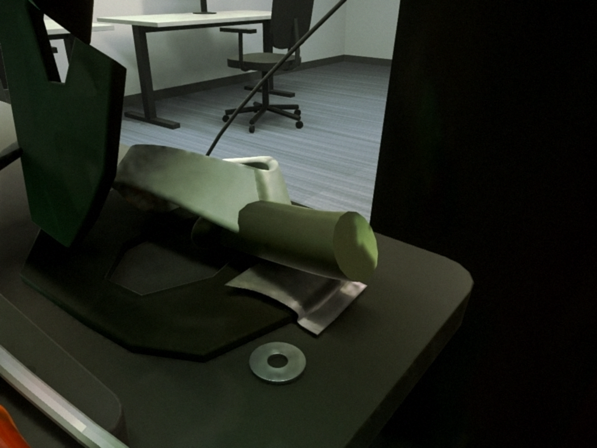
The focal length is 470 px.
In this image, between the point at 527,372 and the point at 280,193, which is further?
the point at 527,372

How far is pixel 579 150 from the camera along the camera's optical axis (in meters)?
0.537

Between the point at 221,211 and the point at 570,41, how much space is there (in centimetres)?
47.8

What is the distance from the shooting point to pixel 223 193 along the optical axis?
0.197m

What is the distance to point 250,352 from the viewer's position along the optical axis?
16.5cm

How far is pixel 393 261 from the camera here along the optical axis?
0.221 m

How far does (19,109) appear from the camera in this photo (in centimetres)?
18.8

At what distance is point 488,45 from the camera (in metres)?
0.536

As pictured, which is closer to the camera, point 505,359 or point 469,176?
point 469,176

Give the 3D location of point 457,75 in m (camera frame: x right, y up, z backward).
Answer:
(0.191, 0.178, -0.561)

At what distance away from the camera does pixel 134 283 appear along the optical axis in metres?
0.203

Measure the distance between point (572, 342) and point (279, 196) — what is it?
596mm

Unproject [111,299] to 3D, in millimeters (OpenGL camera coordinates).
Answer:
(-74, -30, -184)

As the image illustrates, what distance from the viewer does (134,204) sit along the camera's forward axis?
0.242 metres

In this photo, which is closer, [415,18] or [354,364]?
[354,364]

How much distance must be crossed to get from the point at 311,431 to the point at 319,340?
3.9 centimetres

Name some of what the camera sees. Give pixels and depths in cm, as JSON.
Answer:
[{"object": "washer", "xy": [266, 349], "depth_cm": 16.3}]

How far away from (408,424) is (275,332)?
76.7cm
